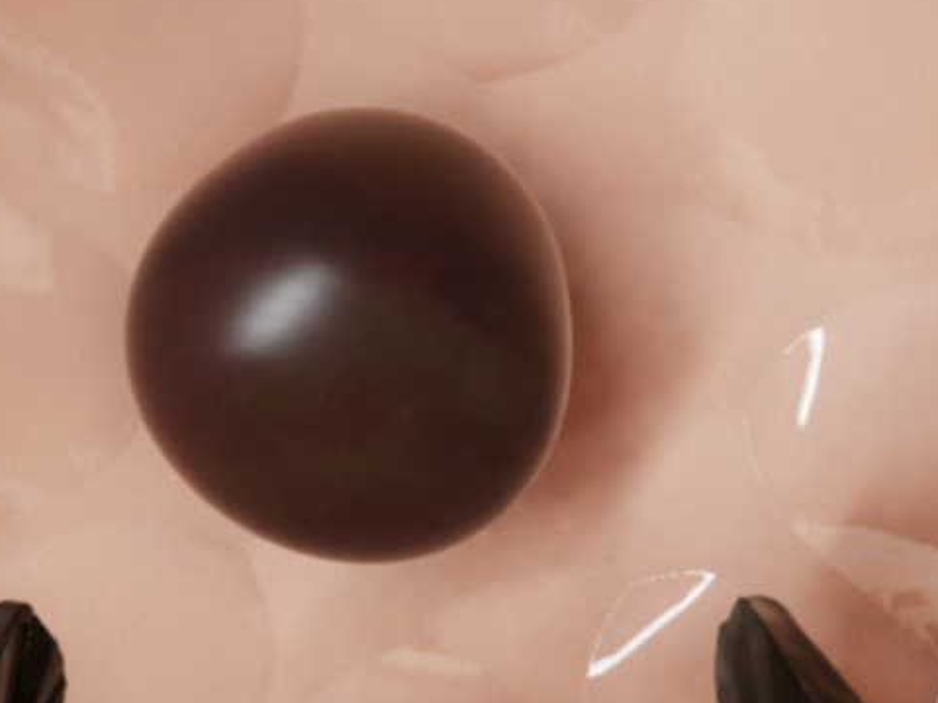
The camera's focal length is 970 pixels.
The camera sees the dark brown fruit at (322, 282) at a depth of 103 mm.
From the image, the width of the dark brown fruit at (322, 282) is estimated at 54 mm.
